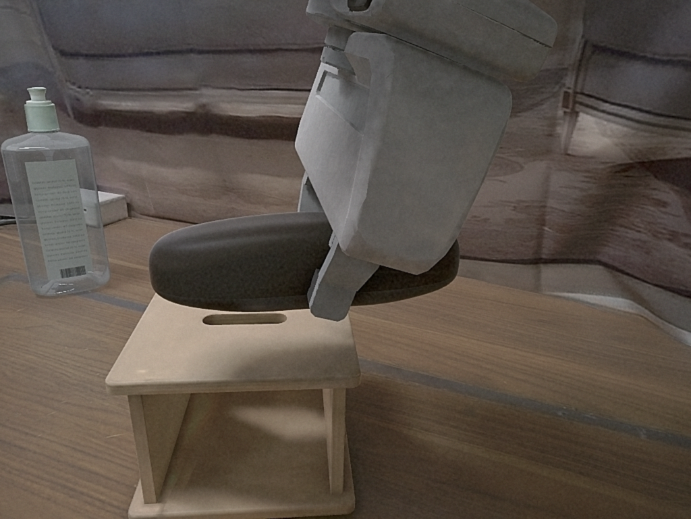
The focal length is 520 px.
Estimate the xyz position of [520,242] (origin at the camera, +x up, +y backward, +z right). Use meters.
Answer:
(0.023, -0.688, 0.231)

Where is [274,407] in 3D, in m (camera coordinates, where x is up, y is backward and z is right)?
(-0.125, -0.442, -0.060)

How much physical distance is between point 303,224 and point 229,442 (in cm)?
22.5

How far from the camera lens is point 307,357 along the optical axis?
0.330m

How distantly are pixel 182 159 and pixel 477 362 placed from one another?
0.559 metres

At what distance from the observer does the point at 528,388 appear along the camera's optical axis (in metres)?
0.493

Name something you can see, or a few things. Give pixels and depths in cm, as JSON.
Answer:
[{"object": "dark elongated rounded case", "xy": [241, 257], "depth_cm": 24.4}, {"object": "large clear pump bottle", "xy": [67, 219], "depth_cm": 61.8}]

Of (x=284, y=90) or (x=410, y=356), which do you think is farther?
(x=284, y=90)

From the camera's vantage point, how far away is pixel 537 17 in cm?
17.2

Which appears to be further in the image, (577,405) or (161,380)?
(577,405)

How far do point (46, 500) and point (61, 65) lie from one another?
29.15 inches

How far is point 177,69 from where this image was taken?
73.6 cm

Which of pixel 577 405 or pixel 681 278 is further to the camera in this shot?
pixel 681 278

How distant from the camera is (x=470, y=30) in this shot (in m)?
0.167

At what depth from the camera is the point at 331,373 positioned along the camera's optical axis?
1.029ft

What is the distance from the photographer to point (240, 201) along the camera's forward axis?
0.826m

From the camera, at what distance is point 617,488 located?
0.380m

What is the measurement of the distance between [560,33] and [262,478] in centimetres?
53.7
